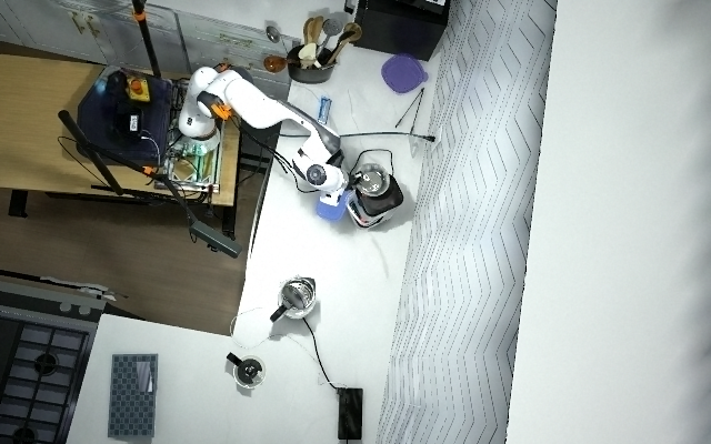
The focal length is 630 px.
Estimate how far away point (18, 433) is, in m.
2.290
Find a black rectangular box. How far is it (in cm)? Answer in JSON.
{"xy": [347, 396], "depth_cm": 246.0}
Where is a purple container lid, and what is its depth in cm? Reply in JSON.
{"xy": [399, 74], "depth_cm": 278.0}
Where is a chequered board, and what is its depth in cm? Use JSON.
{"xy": [136, 413], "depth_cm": 233.8}
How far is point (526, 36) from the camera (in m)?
1.642
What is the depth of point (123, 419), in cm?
234.2
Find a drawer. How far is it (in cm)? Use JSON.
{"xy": [211, 30], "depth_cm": 292.3}
